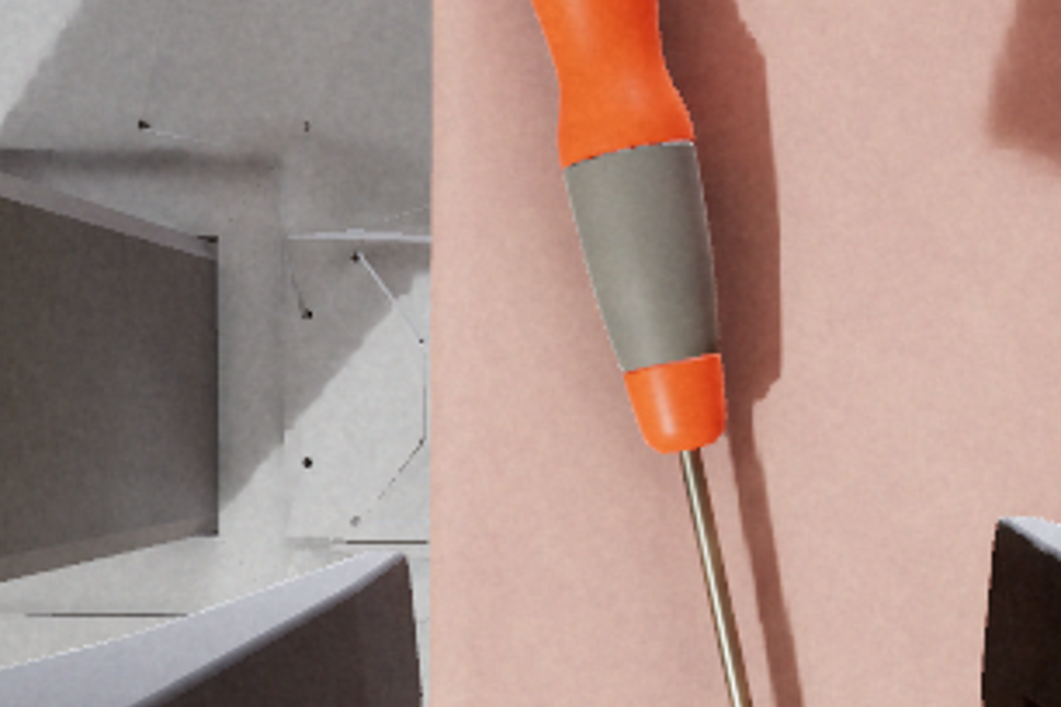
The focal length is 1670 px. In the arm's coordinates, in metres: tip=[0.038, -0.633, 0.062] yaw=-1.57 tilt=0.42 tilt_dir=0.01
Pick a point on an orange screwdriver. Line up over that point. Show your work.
Orange screwdriver: pixel (639, 237)
Spot straight below the gripper: (708, 548)
Error right in the image: about -0.007 m
Error up in the image: about 0.033 m
Image right, in the arm's axes = (cos(yaw), sin(yaw)) = (cos(-1.57), sin(-1.57)) = (0.001, -1.000)
Image up, in the arm's axes = (-sin(yaw), cos(yaw)) = (1.000, 0.001)
Move = error right * image right + error up * image up = -0.007 * (0.001, -1.000) + 0.033 * (1.000, 0.001) = (0.033, 0.007) m
New position = tip + move = (0.038, -0.633) + (0.033, 0.007) = (0.071, -0.626) m
Length of the move = sqrt(0.033^2 + 0.007^2) = 0.034 m
Lined up before the move (within 0.02 m)? 0.034 >= 0.02, so no
